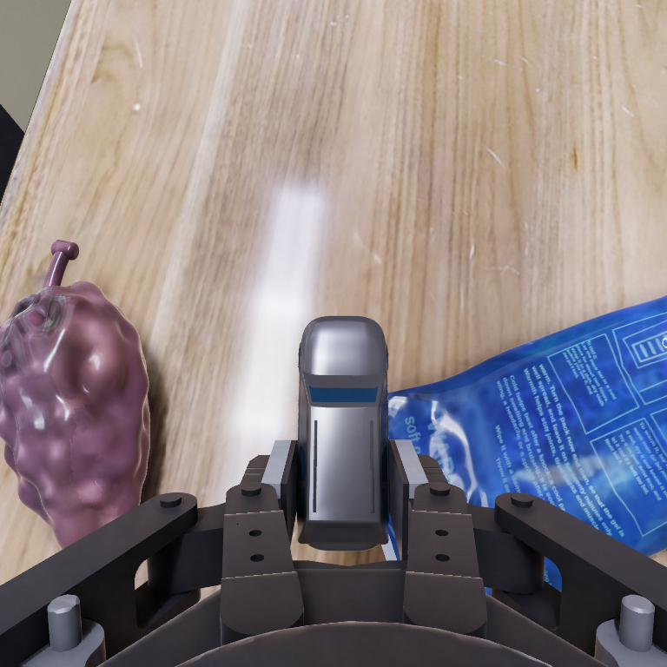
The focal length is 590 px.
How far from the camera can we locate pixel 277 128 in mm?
360

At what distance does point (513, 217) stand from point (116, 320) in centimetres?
22.4

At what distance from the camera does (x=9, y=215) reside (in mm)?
344

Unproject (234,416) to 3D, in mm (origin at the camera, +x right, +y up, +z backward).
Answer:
(-52, -43, -309)

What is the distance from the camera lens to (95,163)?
1.161ft

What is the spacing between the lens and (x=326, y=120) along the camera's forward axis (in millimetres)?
361

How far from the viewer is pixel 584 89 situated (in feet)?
1.200

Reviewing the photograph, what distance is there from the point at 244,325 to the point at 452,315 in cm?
11.5

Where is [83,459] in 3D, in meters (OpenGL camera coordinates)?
(-0.107, -0.054, -0.254)

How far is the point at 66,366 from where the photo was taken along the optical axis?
25.6cm

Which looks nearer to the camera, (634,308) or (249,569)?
(249,569)

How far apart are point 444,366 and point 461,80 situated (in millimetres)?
185

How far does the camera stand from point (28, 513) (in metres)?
0.296

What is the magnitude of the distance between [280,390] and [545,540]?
205 mm

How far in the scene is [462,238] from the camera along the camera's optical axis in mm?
337

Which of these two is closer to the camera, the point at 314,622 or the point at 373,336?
the point at 314,622

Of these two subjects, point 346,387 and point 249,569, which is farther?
point 346,387

